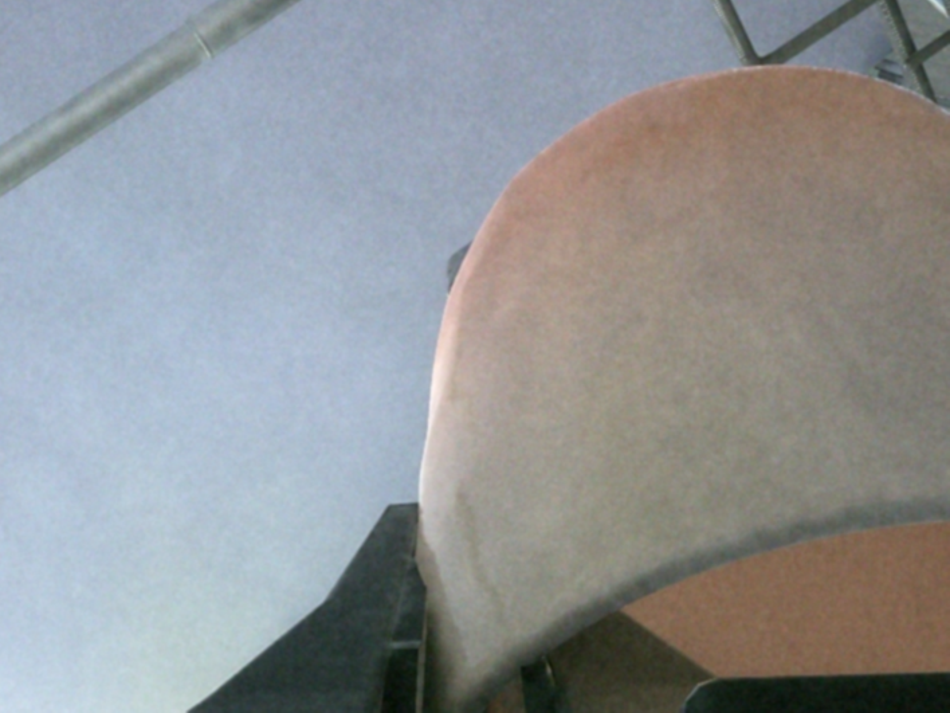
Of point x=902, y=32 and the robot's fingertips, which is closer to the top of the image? Point x=902, y=32 is nearer the top of the image than the robot's fingertips.
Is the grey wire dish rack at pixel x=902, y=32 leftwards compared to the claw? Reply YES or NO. NO
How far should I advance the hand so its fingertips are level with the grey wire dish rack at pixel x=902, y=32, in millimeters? Projected onto the approach axis, the distance from the fingertips to the grey wire dish rack at pixel x=902, y=32 comes to 258 mm.
